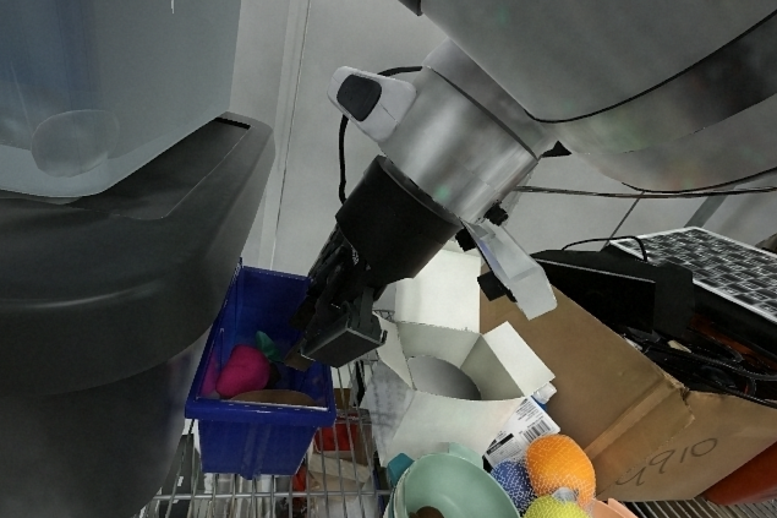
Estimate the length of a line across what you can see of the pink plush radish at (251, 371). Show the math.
Real span ~ 5.7 cm
Edges: (230, 354), (266, 383)
Span in the image = sqrt((266 - 230)**2 + (383 - 354)**2) = 46 px
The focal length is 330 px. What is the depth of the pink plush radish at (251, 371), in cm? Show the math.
Depth = focal length * real span / span in the image = 330 * 5.7 / 46 = 40.9 cm
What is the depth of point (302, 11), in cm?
87.4
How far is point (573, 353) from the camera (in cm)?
44.2
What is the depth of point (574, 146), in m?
0.12
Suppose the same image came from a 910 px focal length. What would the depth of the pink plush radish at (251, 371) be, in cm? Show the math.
Depth = focal length * real span / span in the image = 910 * 5.7 / 46 = 112.8 cm
